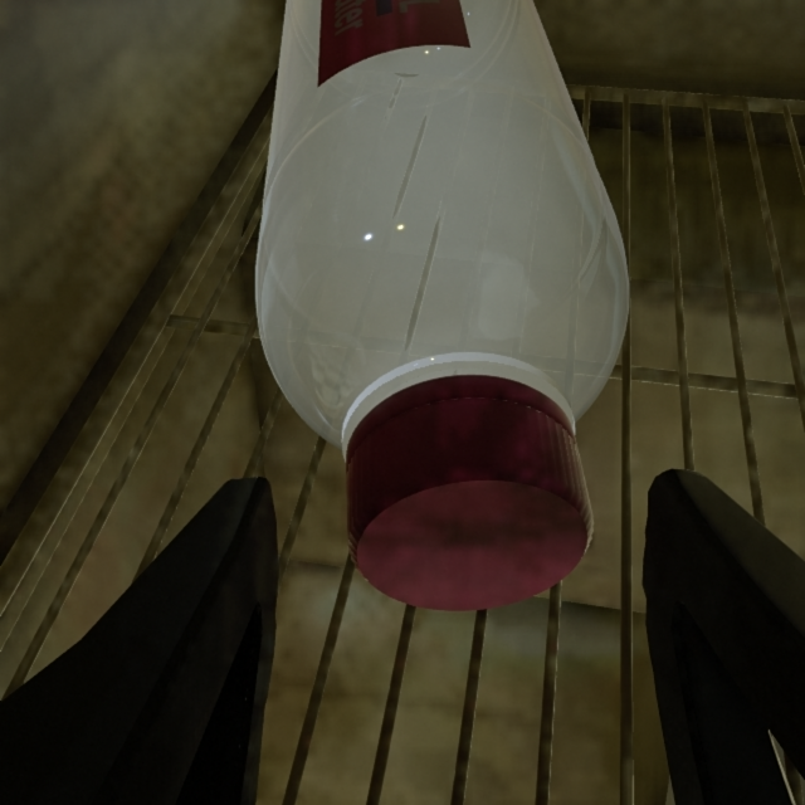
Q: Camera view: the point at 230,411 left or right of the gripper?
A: left
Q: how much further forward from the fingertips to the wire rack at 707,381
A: approx. 6 cm
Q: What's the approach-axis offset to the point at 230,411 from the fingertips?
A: approx. 13 cm
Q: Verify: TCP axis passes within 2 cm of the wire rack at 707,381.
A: nope
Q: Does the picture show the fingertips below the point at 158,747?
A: nope
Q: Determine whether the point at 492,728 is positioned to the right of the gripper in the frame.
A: yep
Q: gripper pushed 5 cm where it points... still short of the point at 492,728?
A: yep
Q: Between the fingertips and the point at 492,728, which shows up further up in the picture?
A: the fingertips
